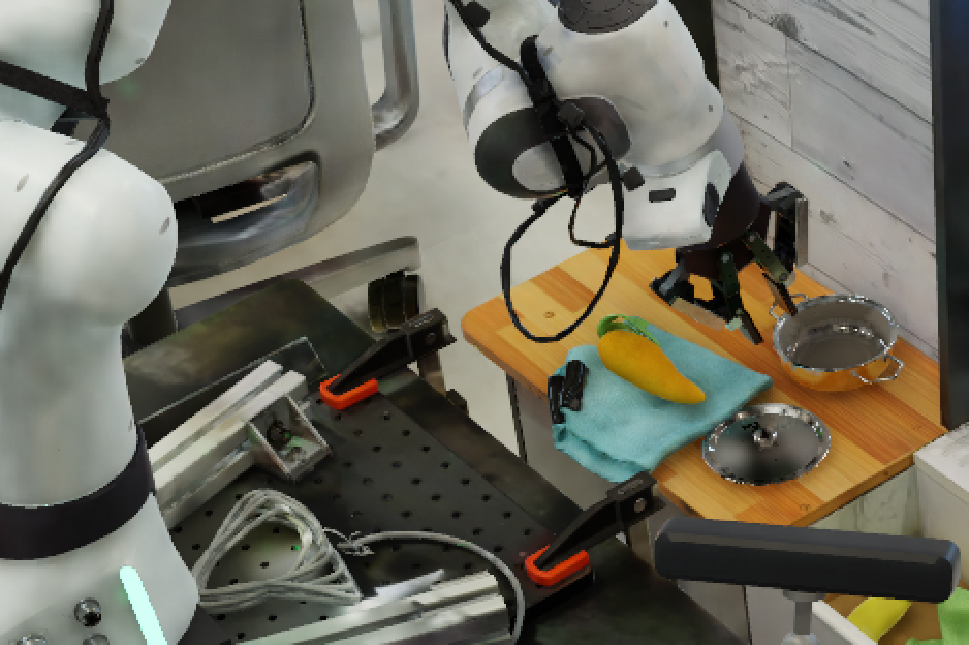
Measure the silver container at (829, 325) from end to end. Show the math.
Real size ≈ 9.8 cm
Edge pixels: (772, 342), (894, 342)
Apparent size = 894 - 772 = 122 px
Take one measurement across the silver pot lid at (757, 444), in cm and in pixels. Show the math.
Real size ≈ 9.9 cm
Edge pixels: (702, 444), (830, 444)
Apparent size = 830 - 702 = 128 px
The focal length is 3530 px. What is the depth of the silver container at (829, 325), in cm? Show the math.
Distance = focal length · real size / apparent size = 3530 · 9.8 / 122 = 283.6 cm
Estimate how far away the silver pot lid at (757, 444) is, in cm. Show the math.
Distance = focal length · real size / apparent size = 3530 · 9.9 / 128 = 273.0 cm
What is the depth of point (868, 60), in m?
2.68
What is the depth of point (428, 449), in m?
2.53
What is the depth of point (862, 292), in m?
2.83
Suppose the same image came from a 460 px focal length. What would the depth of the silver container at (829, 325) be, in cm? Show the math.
Distance = focal length · real size / apparent size = 460 · 9.8 / 122 = 37.0 cm
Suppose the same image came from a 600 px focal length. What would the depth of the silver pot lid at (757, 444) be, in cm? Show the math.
Distance = focal length · real size / apparent size = 600 · 9.9 / 128 = 46.4 cm
